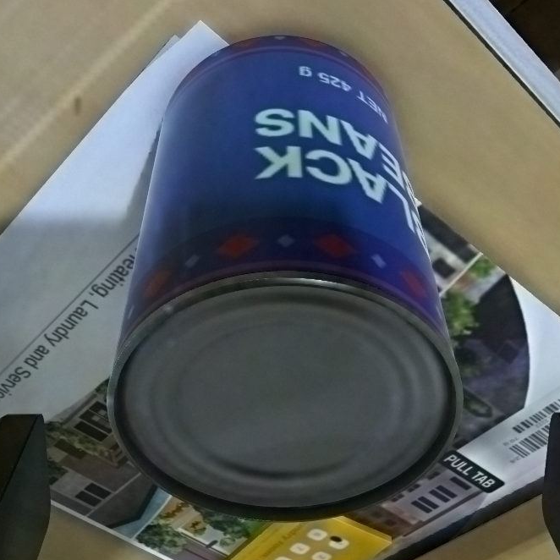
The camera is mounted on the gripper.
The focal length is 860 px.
Operator: Camera distance of the blue sealed food tin seen at column 237, row 325, in mm?
Robot: 167 mm
Operator: Identify the one closer to the camera: the point at column 299, row 282 or the point at column 338, row 456.
Robot: the point at column 299, row 282
Operator: Give an estimate of the distance between the blue sealed food tin seen at column 237, row 325 and the point at column 58, row 306. Use mm.
Robot: 159 mm
